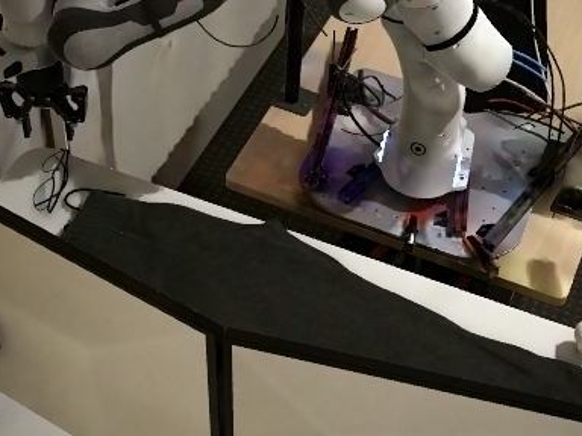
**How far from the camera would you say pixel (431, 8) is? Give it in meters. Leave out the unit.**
1.78

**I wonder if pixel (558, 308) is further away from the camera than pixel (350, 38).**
yes

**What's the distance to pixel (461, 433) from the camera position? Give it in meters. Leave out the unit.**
1.08

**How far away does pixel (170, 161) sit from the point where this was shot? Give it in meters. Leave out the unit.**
3.12

